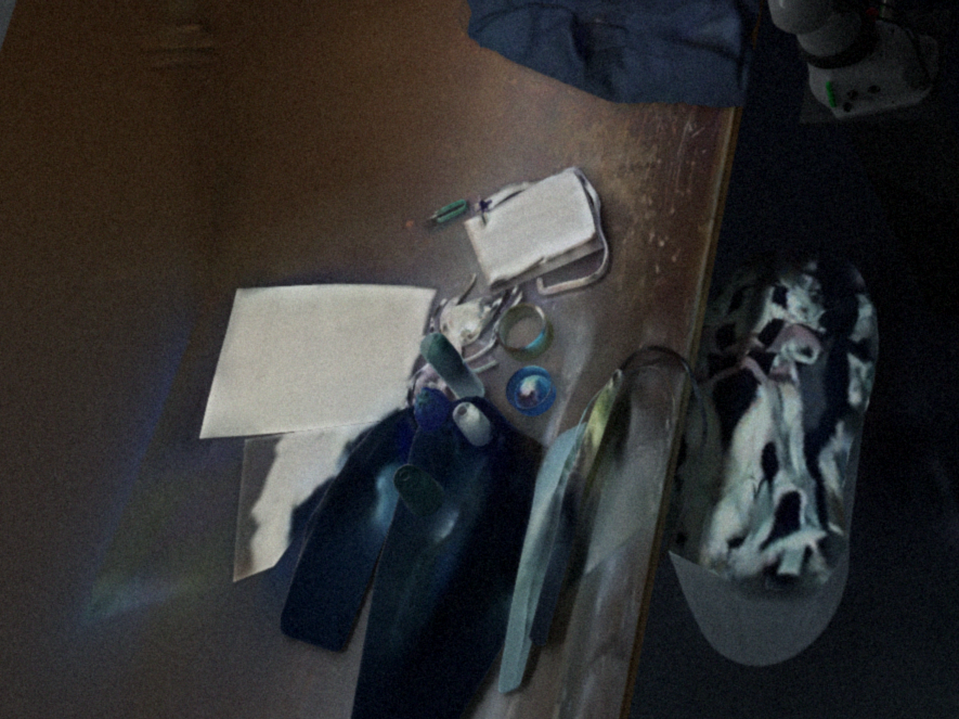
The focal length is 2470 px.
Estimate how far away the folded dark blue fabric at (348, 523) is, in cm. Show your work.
Actual span ≈ 43.2 cm
Endpoints: (304, 641), (390, 414)
Apparent span = √((390 - 304)² + (641 - 414)²) = 243 px
Distance from the camera = focal length · actual span / apparent span = 2470 · 43.2 / 243 = 439.1 cm
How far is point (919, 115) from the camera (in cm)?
423.3
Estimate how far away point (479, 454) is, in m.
4.25
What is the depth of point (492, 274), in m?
4.44
